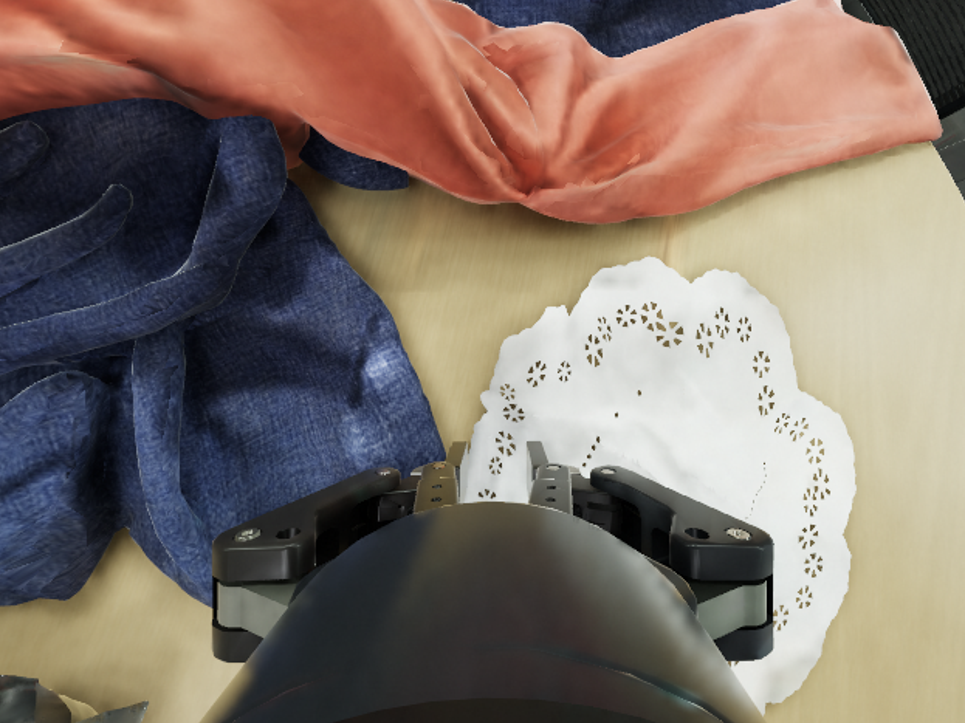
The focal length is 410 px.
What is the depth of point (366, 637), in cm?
3.7
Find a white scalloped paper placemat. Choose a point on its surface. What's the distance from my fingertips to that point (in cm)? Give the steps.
Where the fingertips would meet: pixel (497, 465), depth ≈ 19.2 cm
White scalloped paper placemat: pixel (665, 428), depth ≈ 21.4 cm
Forward = object depth - fingertip depth = 21.4 - 19.2 = 2.2 cm
Right of the fingertips ≈ 8.8 cm
Down from the fingertips ≈ -1.1 cm
Straight-line distance = √(forward² + right² + down²) = √(2.2² + 8.8² + (-1.1)²) = 9.1 cm
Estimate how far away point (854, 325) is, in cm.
25.9
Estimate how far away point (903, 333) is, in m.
0.262
